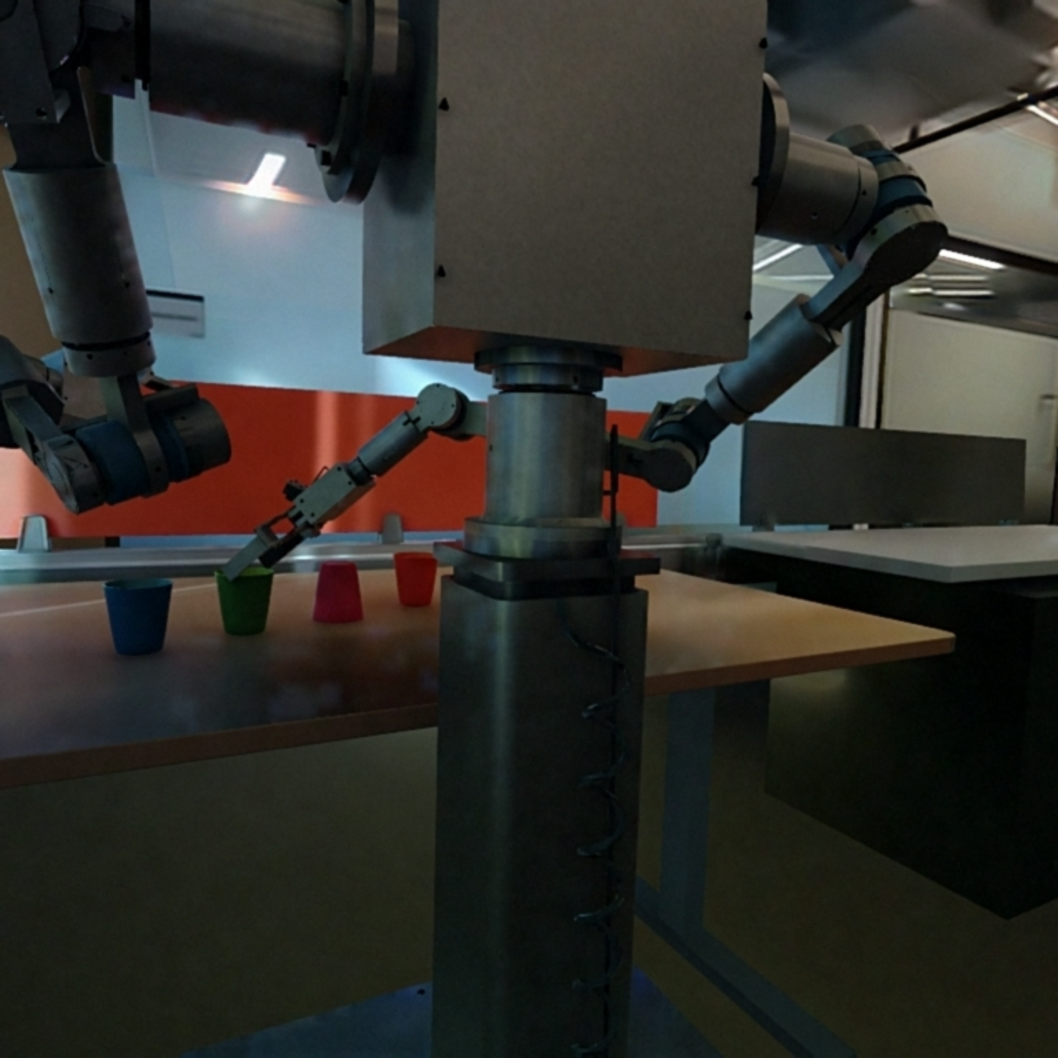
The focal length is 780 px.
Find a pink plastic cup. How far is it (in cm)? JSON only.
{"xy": [334, 605], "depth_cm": 114.4}
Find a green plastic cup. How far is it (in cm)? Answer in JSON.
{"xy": [244, 593], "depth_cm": 103.7}
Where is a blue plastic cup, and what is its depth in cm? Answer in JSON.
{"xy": [146, 598], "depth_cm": 92.5}
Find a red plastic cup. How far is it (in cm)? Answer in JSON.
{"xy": [416, 572], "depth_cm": 127.5}
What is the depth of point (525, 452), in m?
0.609
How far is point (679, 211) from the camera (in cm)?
58.6
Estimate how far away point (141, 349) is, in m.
0.624
